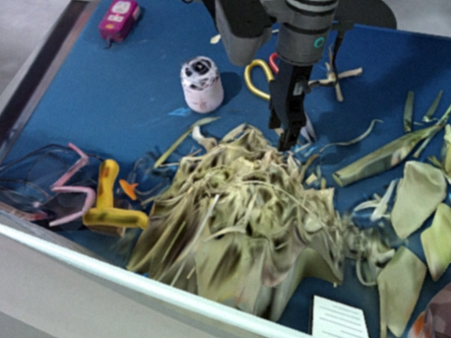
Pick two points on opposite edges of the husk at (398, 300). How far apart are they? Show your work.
Physical size ≈ 5.1 cm
Edge pixels: (379, 292), (414, 307)
Size in the image = √((414 − 379)² + (307 − 292)²) = 38 px
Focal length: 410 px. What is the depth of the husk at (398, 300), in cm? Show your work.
Distance from the camera = focal length × physical size ÷ size in the image = 410 × 5.1 ÷ 38 = 55.0 cm
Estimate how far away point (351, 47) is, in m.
0.826
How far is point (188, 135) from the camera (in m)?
0.762
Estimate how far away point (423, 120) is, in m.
0.718
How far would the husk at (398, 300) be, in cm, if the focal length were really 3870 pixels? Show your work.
Distance from the camera = focal length × physical size ÷ size in the image = 3870 × 5.1 ÷ 38 = 519.4 cm
